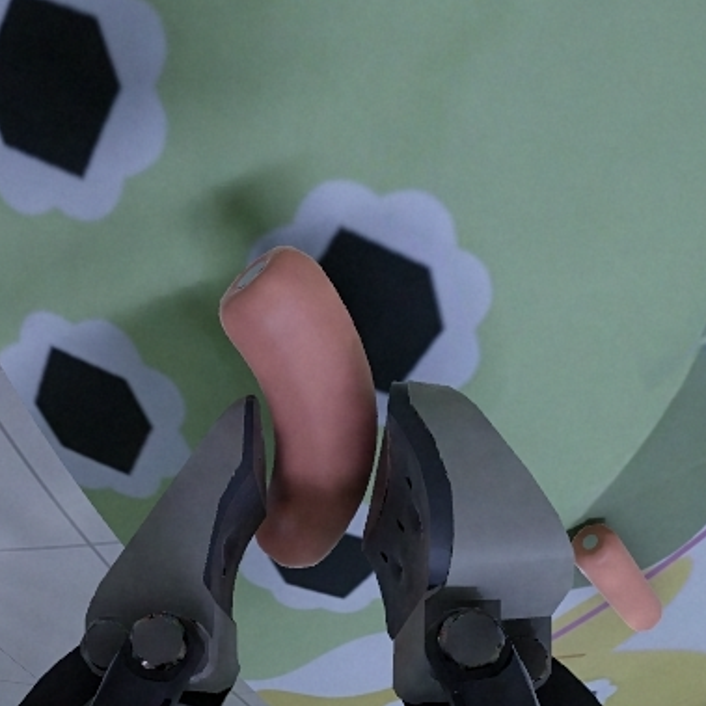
<question>How far does the straight pink stick seen at (621,582) lie from the point of view of this shot?
A) 39 centimetres
B) 19 centimetres</question>
<answer>B</answer>
<question>Need depth of the pink curved stick seen at (319,360) from the camera.
A) 9 centimetres
B) 4 centimetres</question>
<answer>A</answer>
<question>distance from camera to pixel (408,503)?
A) 4 centimetres
B) 16 centimetres
C) 2 centimetres
D) 8 centimetres</question>
<answer>D</answer>
